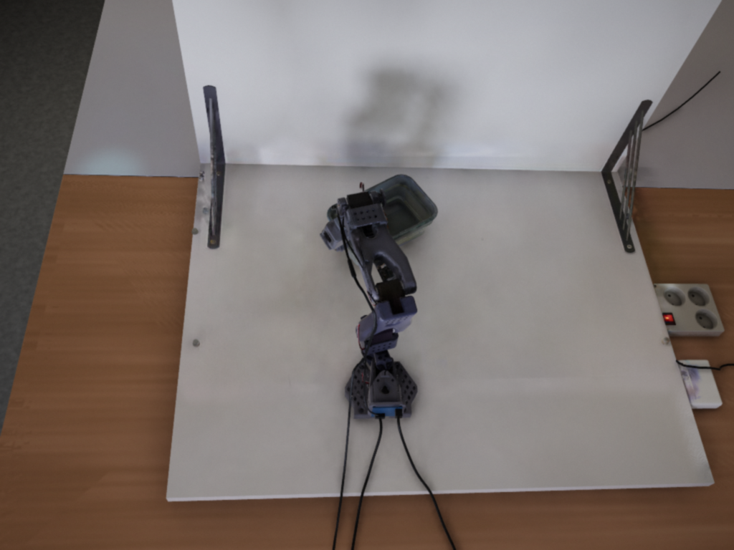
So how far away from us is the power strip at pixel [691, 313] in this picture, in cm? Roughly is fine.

118 centimetres

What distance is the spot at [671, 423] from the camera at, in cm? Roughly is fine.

107 centimetres

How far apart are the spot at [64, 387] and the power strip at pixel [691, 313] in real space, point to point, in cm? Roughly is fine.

103 centimetres

